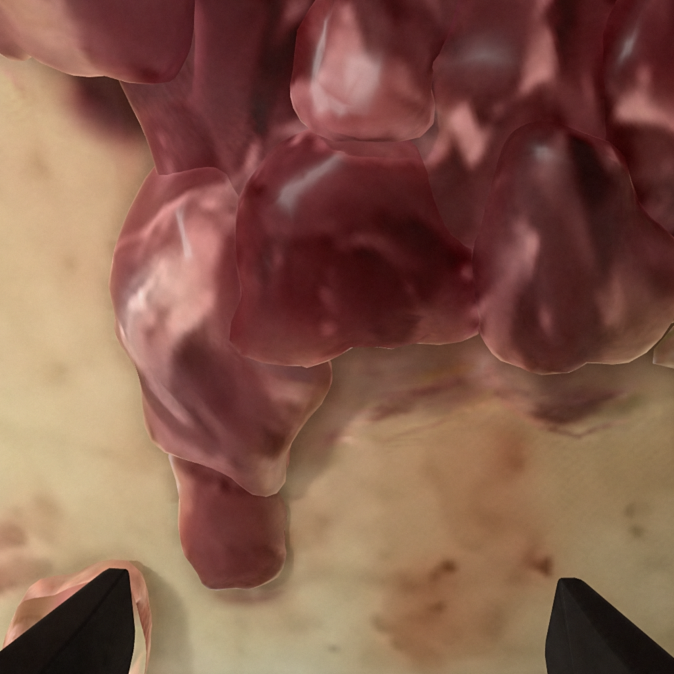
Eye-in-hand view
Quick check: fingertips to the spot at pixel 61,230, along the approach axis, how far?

I'd say 3.4in.

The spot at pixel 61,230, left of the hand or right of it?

My answer: left.

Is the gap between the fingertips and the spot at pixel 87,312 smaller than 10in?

Yep.

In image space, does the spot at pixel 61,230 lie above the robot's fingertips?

Yep.

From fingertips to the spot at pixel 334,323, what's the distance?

roughly 2.1in

